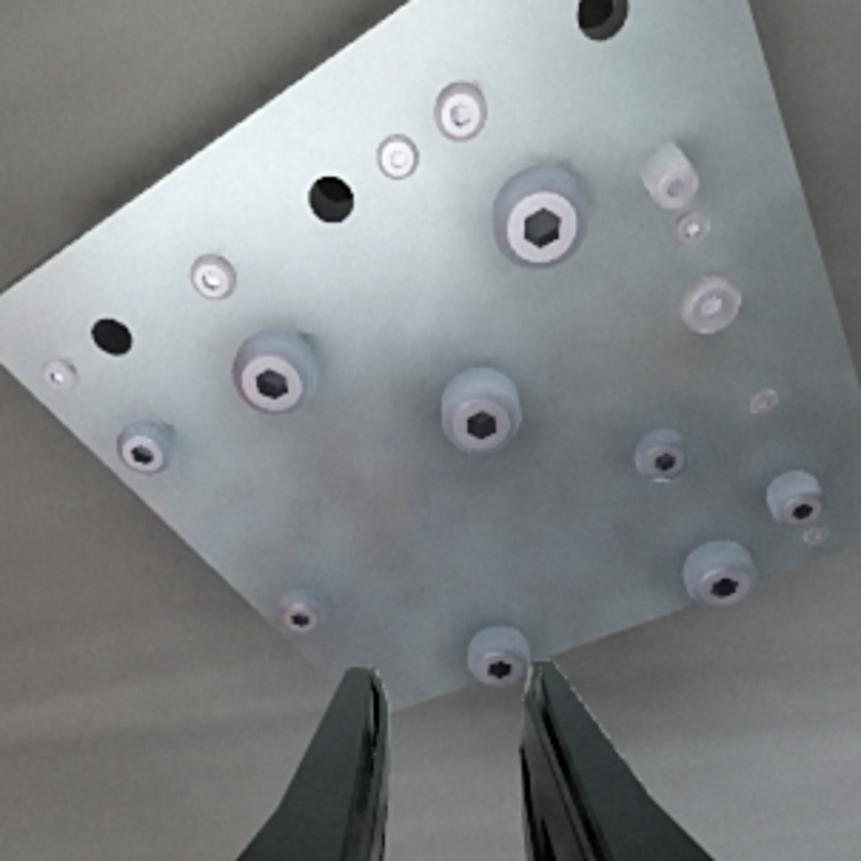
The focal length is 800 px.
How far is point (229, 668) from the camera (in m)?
0.233
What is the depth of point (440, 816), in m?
0.282
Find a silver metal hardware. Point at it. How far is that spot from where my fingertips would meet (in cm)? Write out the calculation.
Where the fingertips would meet: pixel (456, 707), depth ≈ 12.1 cm
Silver metal hardware: pixel (275, 431), depth ≈ 13.3 cm
Ahead = object depth − fingertip depth = 13.3 − 12.1 = 1.2 cm
Right of the fingertips ≈ -2.9 cm
Down from the fingertips ≈ -4.3 cm
Total distance = √(ahead² + right² + down²) = √(1.2² + (-2.9)² + (-4.3)²) = 5.3 cm
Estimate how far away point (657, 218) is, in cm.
10.9
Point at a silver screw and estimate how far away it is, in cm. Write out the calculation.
Pixel: (477, 426)
Opposite edges: (481, 368), (481, 453)
Span in pixels = 453 − 368 = 85 px
Actual span ≈ 1.3 cm
Depth = focal length × actual span ÷ span in pixels = 800 × 1.3 ÷ 85 = 12.2 cm
